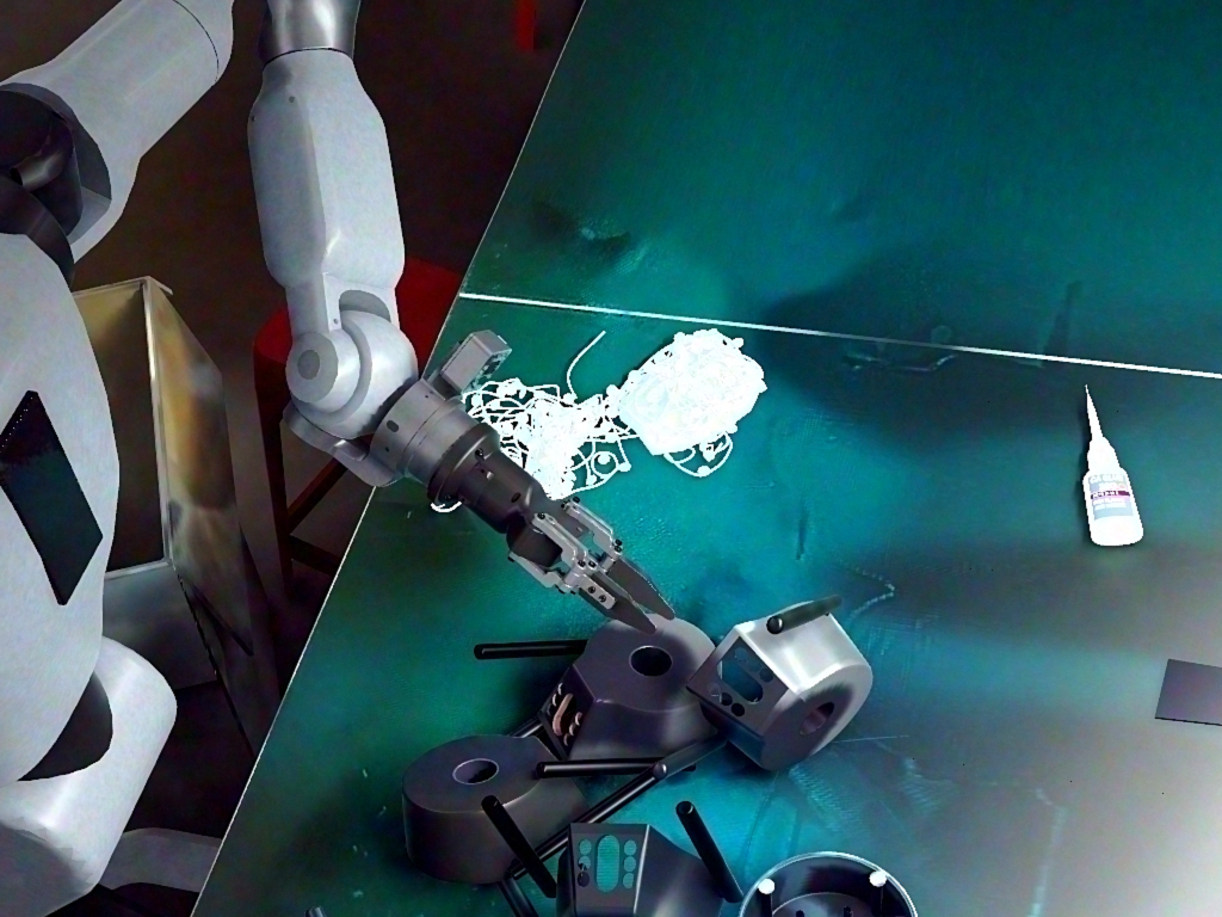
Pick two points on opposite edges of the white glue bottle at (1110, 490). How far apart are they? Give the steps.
Actual span ≈ 3.8 cm
Endpoints: (1085, 494), (1131, 487)
Apparent span = √((1131 − 1085)² + (494 − 487)²) = 47 px
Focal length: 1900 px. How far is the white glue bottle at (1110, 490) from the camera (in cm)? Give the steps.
Distance from the camera = focal length × actual span / apparent span = 1900 × 3.8 / 47 = 153.6 cm
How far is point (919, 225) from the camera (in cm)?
186.3
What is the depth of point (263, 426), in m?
2.353
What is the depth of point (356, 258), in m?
1.425
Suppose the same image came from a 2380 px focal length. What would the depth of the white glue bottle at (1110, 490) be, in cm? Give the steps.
Distance from the camera = focal length × actual span / apparent span = 2380 × 3.8 / 47 = 192.4 cm
